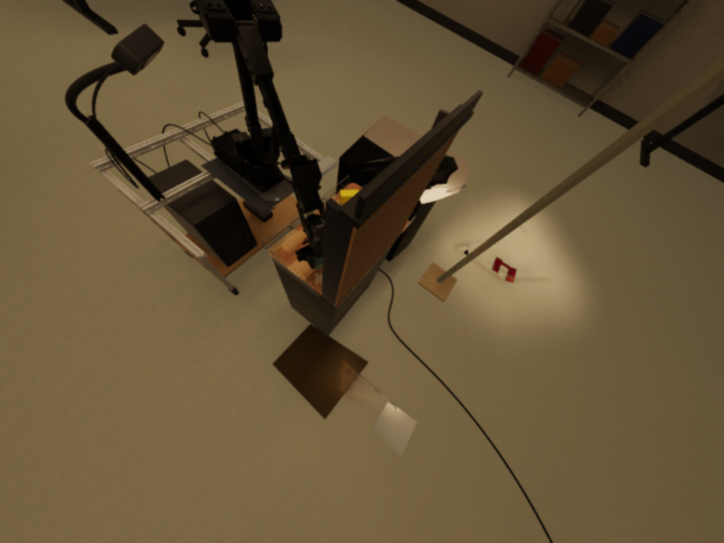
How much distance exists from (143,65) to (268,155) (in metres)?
0.273

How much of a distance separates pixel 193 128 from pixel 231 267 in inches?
20.07

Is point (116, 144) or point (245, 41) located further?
point (116, 144)

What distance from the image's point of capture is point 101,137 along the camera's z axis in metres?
0.432

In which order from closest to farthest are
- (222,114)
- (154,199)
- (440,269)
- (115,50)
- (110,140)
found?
(115,50), (110,140), (154,199), (222,114), (440,269)

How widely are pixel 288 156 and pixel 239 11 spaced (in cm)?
19.1

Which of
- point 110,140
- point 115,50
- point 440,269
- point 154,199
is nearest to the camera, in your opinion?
point 115,50

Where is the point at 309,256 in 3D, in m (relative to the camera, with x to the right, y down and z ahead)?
(-0.119, -0.033, 0.493)

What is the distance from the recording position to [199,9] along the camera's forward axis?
286 millimetres

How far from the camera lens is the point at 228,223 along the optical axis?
775 millimetres

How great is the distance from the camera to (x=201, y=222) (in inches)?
26.84

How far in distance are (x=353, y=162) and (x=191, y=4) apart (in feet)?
2.086

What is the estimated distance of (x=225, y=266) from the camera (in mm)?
932

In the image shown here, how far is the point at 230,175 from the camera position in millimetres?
653

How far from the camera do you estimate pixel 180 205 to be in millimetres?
684

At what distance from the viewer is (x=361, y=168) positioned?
2.797 feet

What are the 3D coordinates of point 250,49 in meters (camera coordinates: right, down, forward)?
(-0.162, -0.323, 0.314)

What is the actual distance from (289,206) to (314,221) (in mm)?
788

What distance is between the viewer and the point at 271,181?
25.08 inches

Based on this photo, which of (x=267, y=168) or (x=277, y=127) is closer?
(x=277, y=127)

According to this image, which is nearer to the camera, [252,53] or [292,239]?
[252,53]

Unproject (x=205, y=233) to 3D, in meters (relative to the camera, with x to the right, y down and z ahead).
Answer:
(-0.522, -0.127, 0.718)

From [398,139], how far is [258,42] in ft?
2.658
